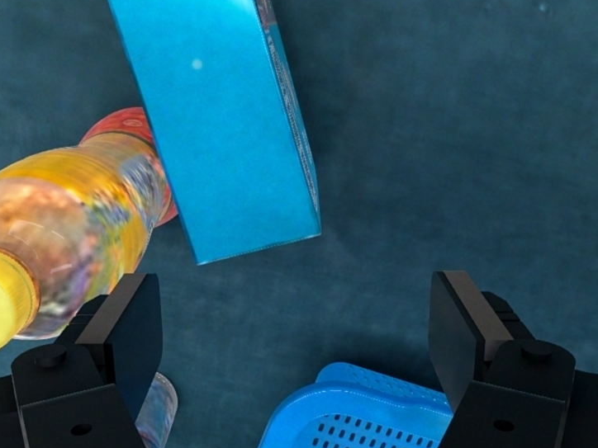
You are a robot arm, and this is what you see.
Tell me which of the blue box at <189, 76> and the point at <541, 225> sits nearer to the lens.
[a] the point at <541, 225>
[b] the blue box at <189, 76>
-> [b]
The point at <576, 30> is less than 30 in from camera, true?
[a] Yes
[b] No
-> [a]
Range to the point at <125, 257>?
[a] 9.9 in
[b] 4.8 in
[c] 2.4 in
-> [a]
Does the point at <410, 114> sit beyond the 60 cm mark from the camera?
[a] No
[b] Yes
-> [a]
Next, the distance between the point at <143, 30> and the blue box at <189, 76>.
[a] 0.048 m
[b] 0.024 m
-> [b]
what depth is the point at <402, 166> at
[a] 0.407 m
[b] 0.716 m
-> [a]
